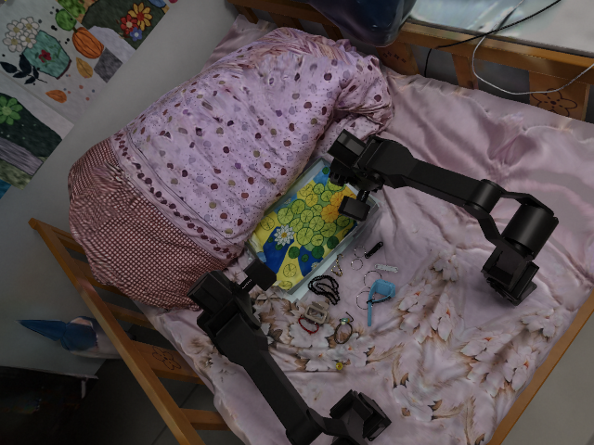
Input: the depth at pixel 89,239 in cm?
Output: 117.2
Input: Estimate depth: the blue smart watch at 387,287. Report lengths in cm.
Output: 109.9
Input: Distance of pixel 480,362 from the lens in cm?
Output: 96.8
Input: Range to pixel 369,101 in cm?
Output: 124.2
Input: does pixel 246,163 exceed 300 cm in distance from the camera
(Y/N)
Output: N
